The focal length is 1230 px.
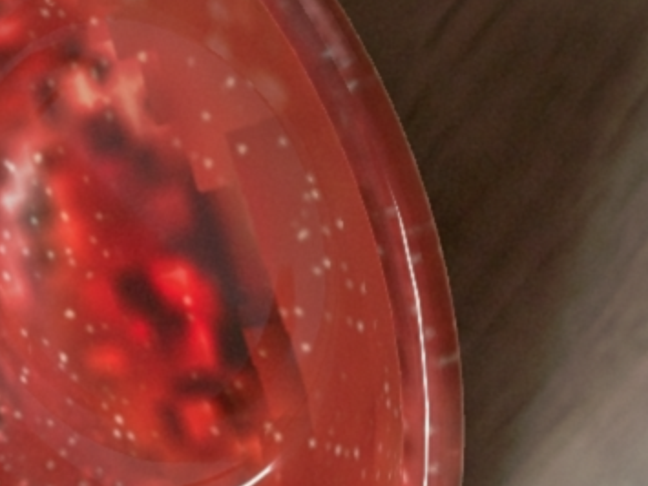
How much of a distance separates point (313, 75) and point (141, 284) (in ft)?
0.296

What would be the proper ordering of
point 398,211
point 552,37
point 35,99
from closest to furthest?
point 398,211 < point 552,37 < point 35,99

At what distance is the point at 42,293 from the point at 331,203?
0.062m

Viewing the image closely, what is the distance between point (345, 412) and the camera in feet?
0.642

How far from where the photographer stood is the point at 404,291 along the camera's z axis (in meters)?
0.130

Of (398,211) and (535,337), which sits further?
(535,337)

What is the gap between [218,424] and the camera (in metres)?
0.212

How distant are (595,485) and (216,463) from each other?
6.7cm

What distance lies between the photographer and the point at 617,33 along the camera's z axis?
169 mm

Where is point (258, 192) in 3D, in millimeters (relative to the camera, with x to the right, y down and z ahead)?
(-11, -8, 197)

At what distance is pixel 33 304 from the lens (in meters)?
0.224

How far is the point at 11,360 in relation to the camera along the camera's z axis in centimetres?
23.0

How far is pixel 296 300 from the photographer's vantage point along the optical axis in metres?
0.199

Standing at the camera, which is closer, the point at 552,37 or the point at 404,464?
the point at 404,464

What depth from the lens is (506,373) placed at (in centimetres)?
18.7

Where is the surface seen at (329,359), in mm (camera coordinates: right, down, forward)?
(1, 19, 198)

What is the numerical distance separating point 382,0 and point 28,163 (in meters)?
0.073

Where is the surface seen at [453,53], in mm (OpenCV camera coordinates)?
(19, -28, 180)

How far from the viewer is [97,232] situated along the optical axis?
213 mm

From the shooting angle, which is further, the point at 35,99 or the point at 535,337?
the point at 35,99

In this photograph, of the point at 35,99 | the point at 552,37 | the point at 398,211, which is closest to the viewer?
the point at 398,211

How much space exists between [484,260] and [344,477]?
41 mm
